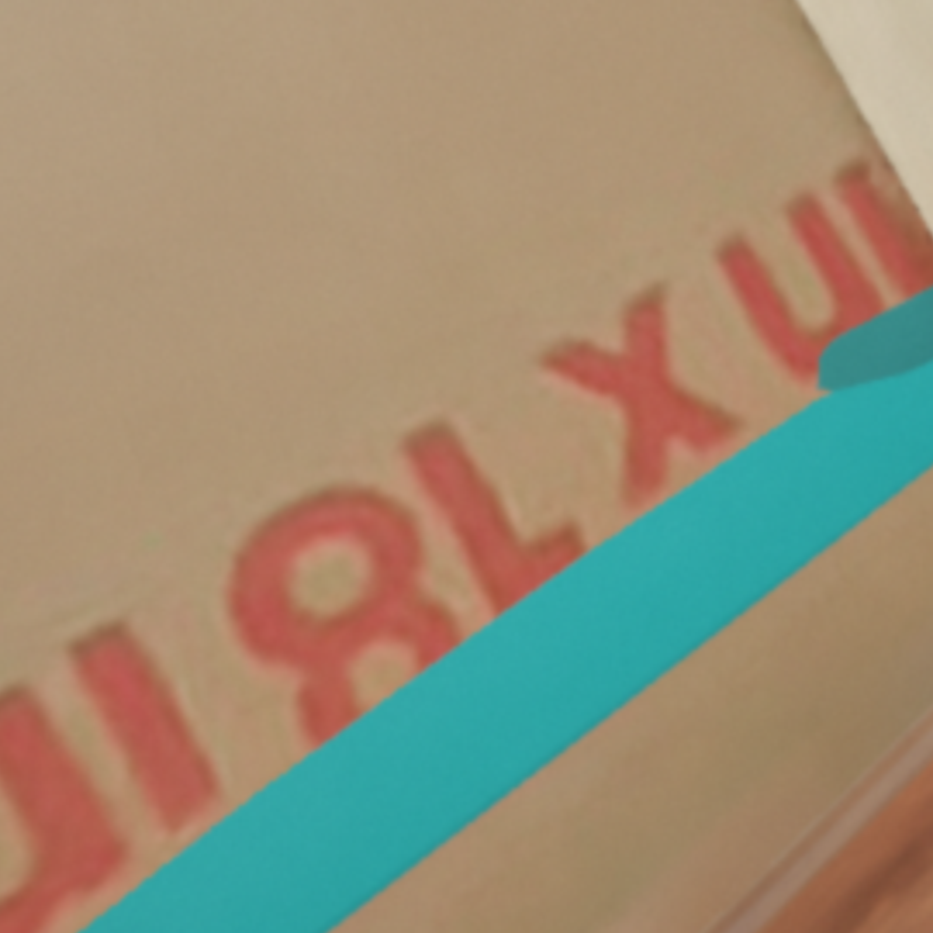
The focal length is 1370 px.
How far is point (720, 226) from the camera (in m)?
0.195
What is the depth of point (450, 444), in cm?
17.0
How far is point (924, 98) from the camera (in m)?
0.216
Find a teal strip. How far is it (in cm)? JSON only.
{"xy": [291, 831], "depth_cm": 15.2}
